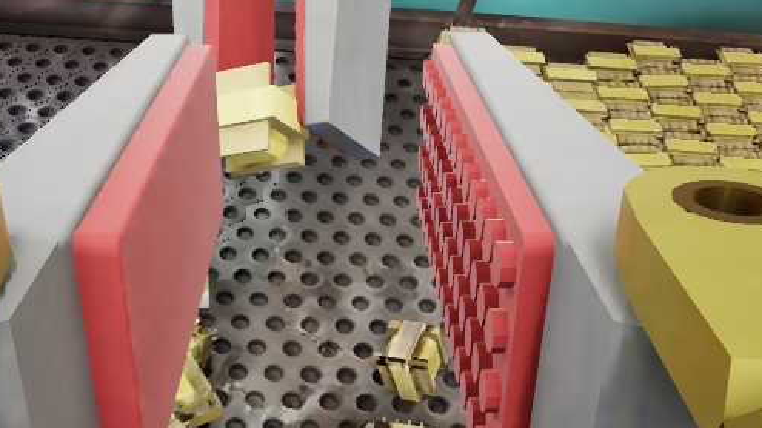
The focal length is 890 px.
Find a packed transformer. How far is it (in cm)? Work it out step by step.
Pixel: (685, 122)
Opposite edges: (649, 113), (703, 117)
Size in pixels = sqrt((703 - 649)^2 + (117 - 113)^2) = 54 px
Actual size: about 1.9 cm
Distance = focal length * actual size / size in pixels = 890 * 1.9 / 54 = 31.3 cm
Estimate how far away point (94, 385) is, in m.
0.06
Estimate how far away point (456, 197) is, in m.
0.08
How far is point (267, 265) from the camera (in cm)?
26.9
